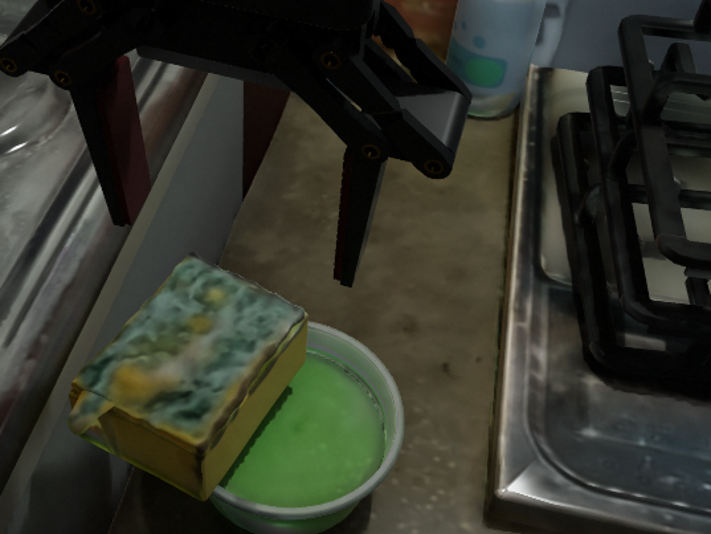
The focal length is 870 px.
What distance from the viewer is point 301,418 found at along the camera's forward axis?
1.496ft

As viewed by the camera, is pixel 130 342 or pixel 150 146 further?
pixel 150 146

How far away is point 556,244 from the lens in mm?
595

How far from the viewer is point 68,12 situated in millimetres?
252

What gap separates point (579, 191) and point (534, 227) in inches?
1.68

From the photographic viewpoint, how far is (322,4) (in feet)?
0.729

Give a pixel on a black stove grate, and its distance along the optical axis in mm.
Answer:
(690, 322), 485 mm

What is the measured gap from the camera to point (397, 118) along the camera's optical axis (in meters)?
0.252

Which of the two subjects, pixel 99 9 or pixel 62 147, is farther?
pixel 62 147

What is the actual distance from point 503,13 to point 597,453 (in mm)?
328

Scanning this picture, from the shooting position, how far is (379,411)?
463 mm

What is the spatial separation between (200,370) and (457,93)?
0.189m

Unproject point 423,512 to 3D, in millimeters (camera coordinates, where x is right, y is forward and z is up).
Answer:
(35, 463, -129)

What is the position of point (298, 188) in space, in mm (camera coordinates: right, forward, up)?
(-41, 633, 57)

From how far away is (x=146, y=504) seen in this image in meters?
0.450

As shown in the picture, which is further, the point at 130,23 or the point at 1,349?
the point at 1,349

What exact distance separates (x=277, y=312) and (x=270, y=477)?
0.083m

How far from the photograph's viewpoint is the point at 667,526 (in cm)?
44.8
